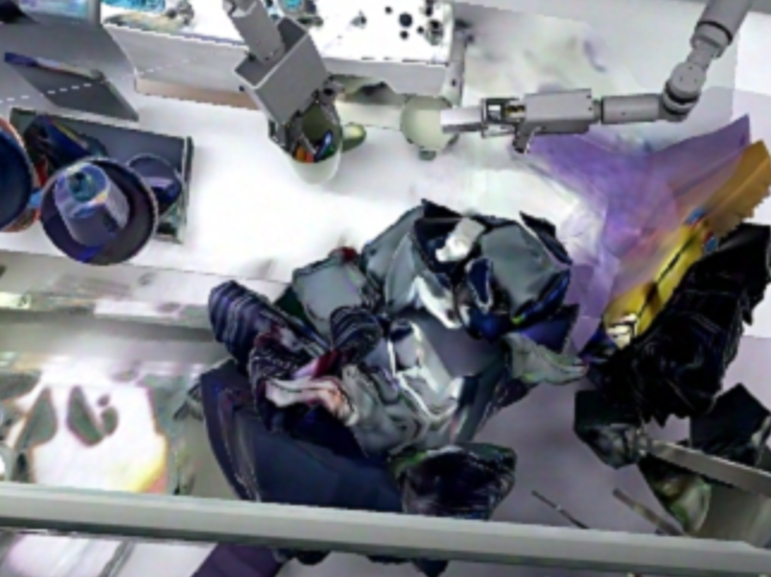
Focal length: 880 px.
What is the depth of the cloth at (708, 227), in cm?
138.6
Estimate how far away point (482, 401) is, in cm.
118.4
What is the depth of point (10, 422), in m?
1.446
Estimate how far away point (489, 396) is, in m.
1.184
